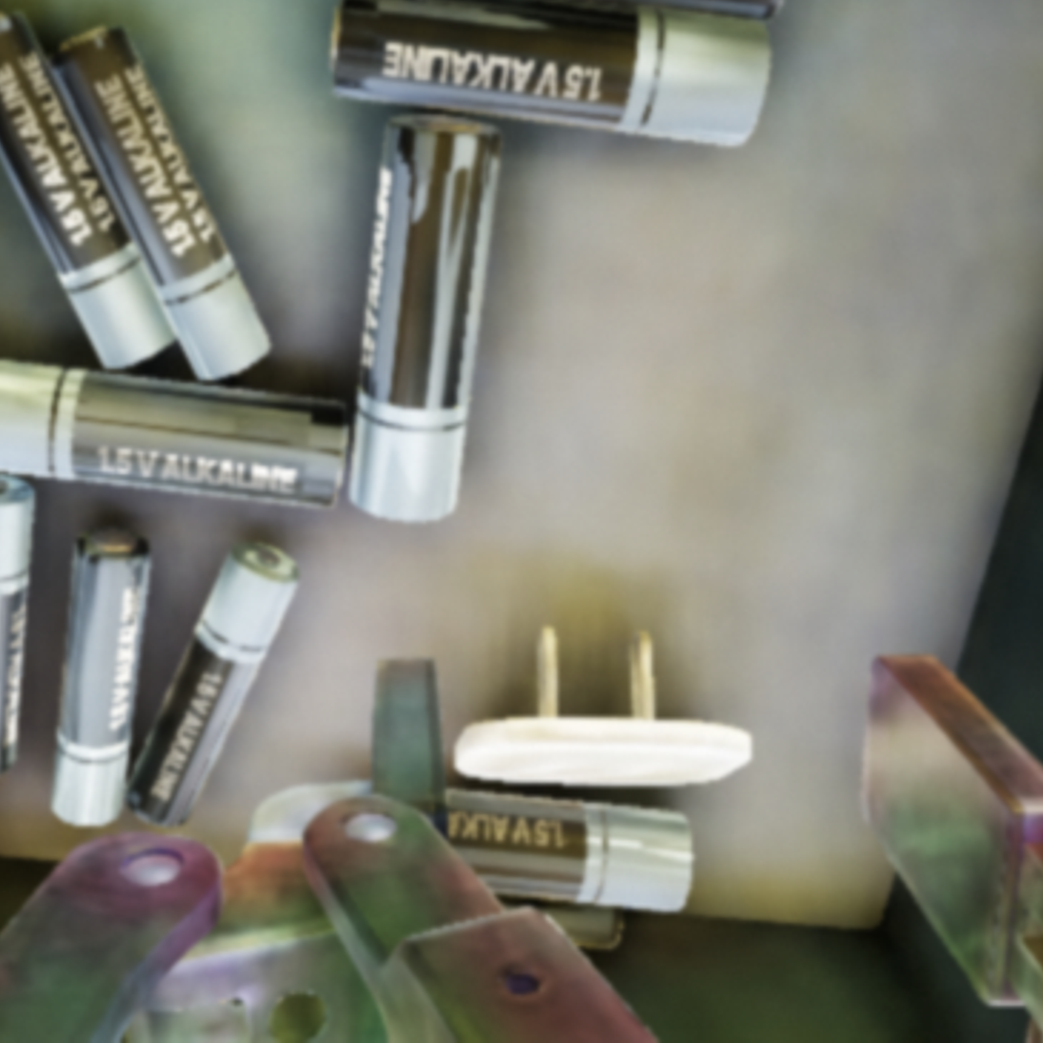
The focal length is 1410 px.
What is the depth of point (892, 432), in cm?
19.1
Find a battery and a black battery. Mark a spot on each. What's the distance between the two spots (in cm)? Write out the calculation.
Battery: pixel (227, 344), depth ≈ 17.6 cm
Black battery: pixel (410, 438), depth ≈ 17.6 cm
Gap across the image ≈ 2.6 cm
Depth gap = 17.6 - 17.6 = 0.0 cm
Straight-line distance = √(gap across the image² + depth gap²) = √(2.6² + 0.0²) = 2.6 cm
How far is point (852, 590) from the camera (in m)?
0.200
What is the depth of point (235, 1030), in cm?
11.9
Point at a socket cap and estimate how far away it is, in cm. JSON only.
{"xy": [532, 741], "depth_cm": 17.8}
